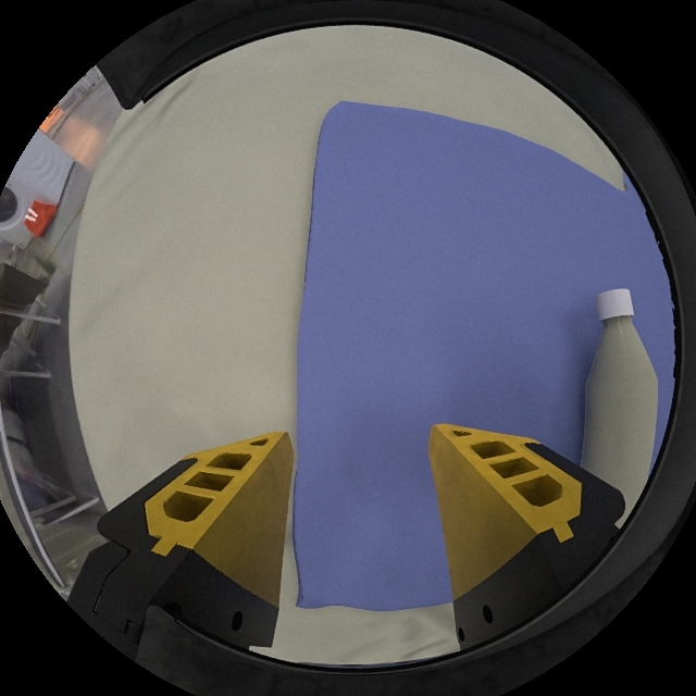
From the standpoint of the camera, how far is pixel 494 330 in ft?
0.54

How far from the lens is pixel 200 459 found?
0.06m

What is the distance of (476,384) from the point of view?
0.16 metres

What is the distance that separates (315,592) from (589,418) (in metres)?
0.26

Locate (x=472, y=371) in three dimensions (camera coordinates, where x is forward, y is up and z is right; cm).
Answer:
(16.2, -1.6, 8.4)

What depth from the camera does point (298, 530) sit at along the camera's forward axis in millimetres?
154

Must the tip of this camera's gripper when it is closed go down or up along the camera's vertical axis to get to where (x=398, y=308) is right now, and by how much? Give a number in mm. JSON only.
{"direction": "up", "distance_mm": 60}

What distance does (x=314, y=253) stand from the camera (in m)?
0.17

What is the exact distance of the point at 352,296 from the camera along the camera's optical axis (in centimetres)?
16.9

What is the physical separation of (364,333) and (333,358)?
0.084ft

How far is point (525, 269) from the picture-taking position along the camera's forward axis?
0.17m

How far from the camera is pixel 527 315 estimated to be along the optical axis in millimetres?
165

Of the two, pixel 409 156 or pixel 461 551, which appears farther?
pixel 409 156

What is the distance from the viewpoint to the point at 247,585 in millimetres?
42

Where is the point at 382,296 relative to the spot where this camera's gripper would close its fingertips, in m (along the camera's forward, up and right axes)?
(0.076, 0.068, 0.018)

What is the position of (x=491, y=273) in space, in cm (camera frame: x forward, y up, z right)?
(16.9, 5.5, 10.6)

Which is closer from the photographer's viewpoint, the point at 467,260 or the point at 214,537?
the point at 214,537

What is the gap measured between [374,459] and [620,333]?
0.20m

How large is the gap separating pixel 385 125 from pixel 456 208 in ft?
0.38

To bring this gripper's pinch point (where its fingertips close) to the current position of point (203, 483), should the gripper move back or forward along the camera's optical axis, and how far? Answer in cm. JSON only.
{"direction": "back", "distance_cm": 3.5}

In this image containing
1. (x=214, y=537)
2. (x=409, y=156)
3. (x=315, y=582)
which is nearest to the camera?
(x=214, y=537)

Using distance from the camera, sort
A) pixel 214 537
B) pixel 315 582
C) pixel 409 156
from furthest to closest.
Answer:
1. pixel 409 156
2. pixel 315 582
3. pixel 214 537

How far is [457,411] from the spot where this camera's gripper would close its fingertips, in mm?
96

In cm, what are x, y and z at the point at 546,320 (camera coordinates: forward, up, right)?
(16.4, 2.2, 15.6)

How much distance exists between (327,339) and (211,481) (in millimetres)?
119

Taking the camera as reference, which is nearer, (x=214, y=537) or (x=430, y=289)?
(x=214, y=537)

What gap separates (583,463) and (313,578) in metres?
0.23
